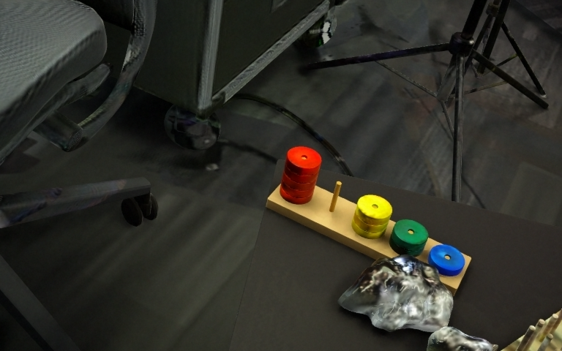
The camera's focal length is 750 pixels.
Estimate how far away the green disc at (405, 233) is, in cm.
73.0
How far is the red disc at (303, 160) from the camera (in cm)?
77.1
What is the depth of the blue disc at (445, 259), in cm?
71.1
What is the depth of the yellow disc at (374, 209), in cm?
75.0
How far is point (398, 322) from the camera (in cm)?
67.9
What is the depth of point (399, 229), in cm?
75.6
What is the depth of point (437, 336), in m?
0.66
